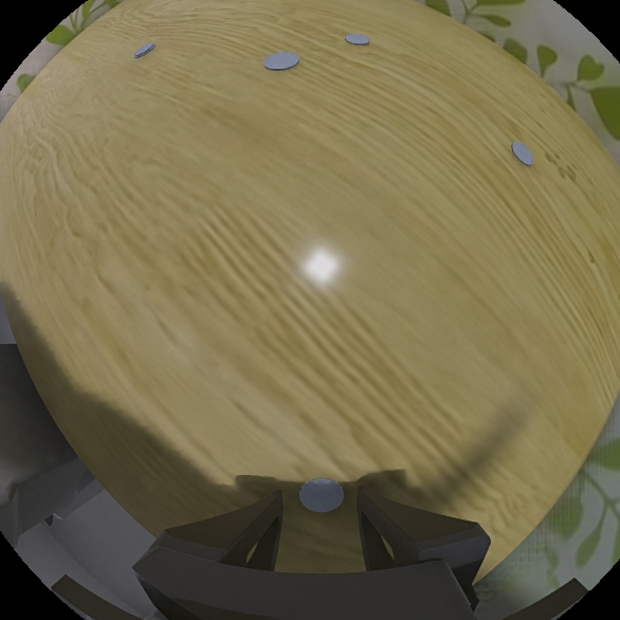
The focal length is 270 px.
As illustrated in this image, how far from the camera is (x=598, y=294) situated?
0.112 meters

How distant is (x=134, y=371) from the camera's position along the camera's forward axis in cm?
12.2

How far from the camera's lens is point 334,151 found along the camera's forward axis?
0.125m

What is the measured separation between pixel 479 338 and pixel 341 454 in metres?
0.090

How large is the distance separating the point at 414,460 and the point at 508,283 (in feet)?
0.349

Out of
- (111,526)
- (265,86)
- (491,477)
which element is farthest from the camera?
(111,526)

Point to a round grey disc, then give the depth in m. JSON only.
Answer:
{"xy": [318, 489], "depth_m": 0.112}

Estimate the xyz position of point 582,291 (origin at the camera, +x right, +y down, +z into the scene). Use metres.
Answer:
(0.183, -0.013, 0.113)

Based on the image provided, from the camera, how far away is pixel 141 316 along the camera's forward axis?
12.4 cm

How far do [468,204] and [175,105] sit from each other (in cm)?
20.3

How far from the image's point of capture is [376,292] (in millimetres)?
120

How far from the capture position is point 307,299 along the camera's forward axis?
4.75 inches

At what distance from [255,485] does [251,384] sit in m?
0.055

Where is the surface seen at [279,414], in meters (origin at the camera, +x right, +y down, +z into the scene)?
(-0.014, 0.048, 0.118)

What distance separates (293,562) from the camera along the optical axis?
4.36 inches

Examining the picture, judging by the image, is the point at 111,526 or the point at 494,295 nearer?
the point at 494,295

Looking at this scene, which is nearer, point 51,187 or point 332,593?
point 332,593

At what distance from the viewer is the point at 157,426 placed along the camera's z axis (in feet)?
0.393
